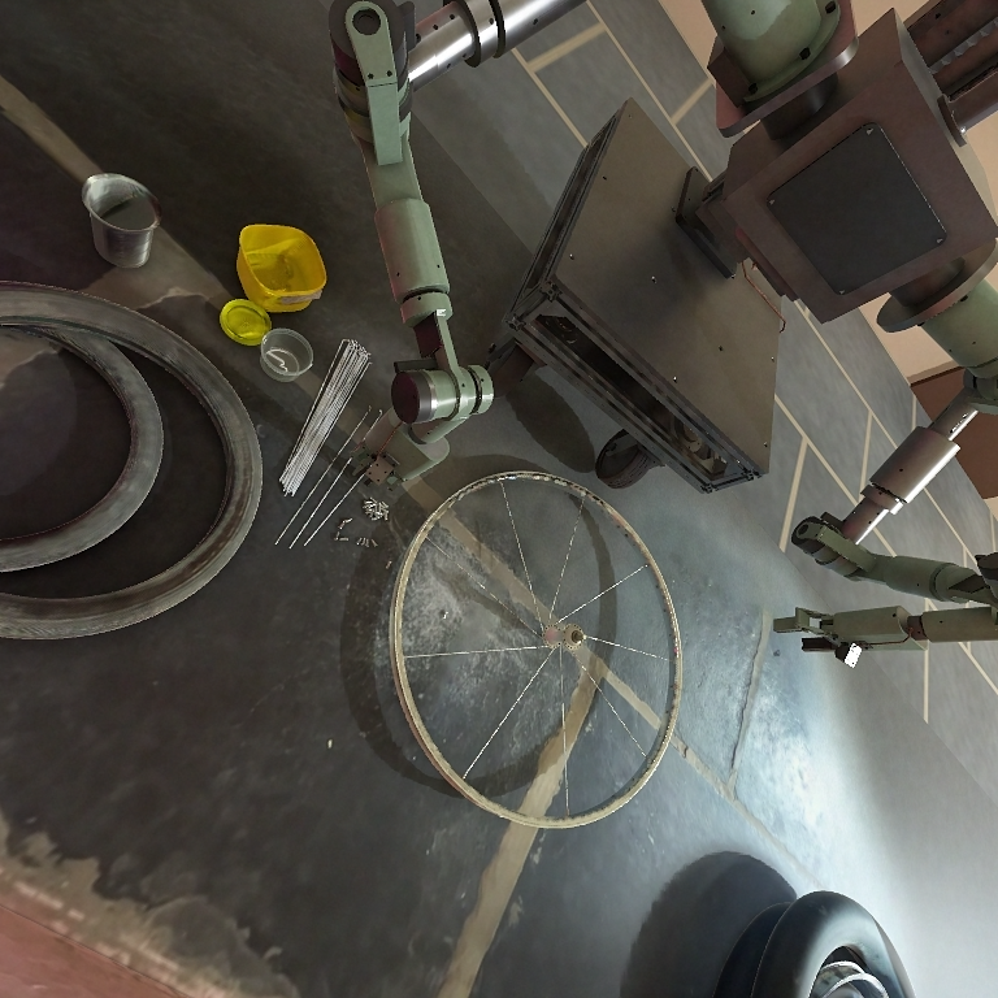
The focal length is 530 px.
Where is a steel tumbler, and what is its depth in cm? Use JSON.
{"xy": [121, 237], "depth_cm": 70.9}
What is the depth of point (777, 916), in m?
1.13
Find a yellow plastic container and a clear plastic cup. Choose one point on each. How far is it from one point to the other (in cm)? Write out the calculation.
Yellow plastic container: pixel (296, 280), depth ~ 92.7 cm
Clear plastic cup: pixel (289, 356), depth ~ 88.3 cm
Offset across the image ~ 14.7 cm
Depth offset = 92.7 - 88.3 = 4.4 cm
Distance = sqrt(offset across the image**2 + depth offset**2) = sqrt(14.7**2 + 4.4**2) = 15.3 cm
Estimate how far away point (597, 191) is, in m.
0.87
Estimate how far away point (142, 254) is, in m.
0.76
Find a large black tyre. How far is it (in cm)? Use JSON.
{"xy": [169, 348], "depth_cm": 71.5}
